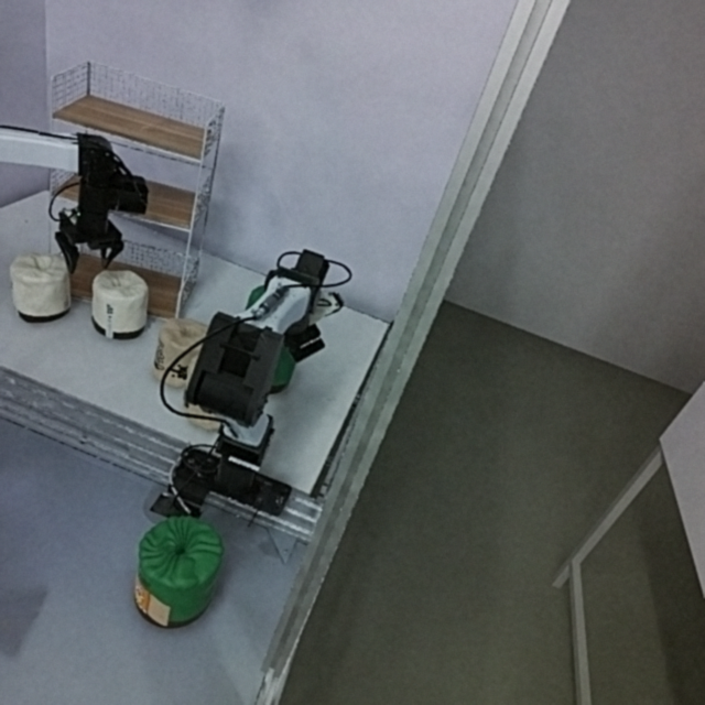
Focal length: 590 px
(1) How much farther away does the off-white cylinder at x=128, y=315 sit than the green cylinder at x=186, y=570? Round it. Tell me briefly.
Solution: Approximately 48 cm.
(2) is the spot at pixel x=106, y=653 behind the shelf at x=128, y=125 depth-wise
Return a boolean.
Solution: False
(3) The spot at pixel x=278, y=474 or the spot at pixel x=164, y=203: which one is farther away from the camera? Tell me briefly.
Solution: I'd go with the spot at pixel x=164, y=203.
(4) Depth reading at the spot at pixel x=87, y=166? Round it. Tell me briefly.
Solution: About 107 cm.
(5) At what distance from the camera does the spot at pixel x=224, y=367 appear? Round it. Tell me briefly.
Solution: That's 75 cm.
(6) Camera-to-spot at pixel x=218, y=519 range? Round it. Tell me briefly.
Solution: 103 cm or so.
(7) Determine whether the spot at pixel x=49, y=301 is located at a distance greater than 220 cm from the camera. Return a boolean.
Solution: False
